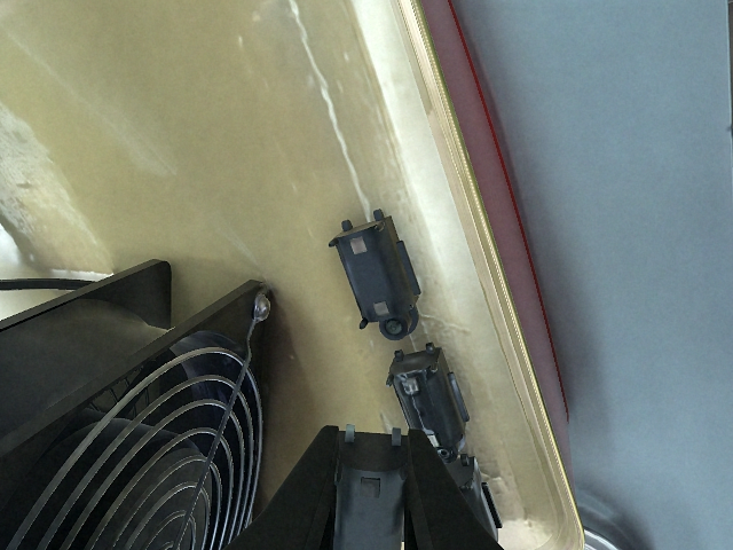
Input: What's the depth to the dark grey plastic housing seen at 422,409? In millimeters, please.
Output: About 147 mm.
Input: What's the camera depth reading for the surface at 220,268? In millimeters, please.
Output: About 166 mm.
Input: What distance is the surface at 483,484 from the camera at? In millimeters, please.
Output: About 160 mm.
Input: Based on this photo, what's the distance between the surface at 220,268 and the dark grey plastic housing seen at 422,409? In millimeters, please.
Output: About 76 mm.
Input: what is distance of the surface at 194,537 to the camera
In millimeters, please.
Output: About 140 mm.
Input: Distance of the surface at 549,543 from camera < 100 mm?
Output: Nope.
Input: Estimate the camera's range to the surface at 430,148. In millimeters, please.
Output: About 140 mm.
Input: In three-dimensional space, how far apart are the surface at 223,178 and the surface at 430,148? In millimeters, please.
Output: About 62 mm.
